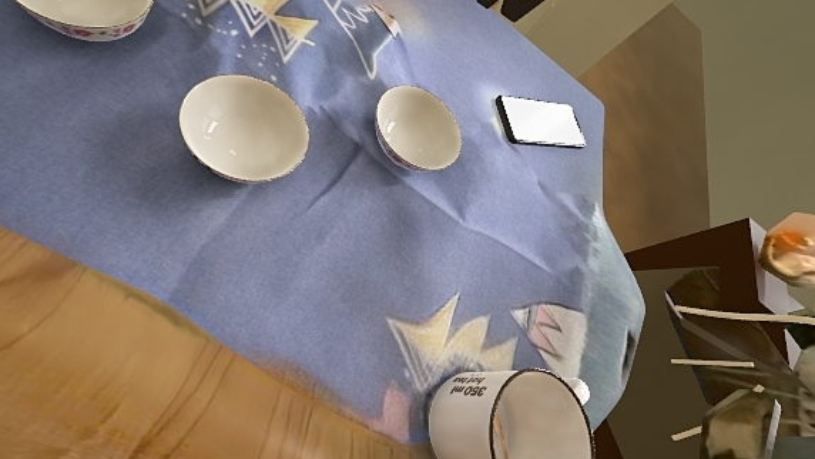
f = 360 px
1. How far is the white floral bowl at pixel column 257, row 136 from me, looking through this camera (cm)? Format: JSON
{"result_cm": 30.4}
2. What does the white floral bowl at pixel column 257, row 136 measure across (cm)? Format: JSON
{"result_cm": 9.2}
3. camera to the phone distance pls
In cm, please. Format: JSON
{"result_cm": 46.2}
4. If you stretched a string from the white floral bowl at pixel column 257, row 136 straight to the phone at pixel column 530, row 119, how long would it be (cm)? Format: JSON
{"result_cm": 34.2}
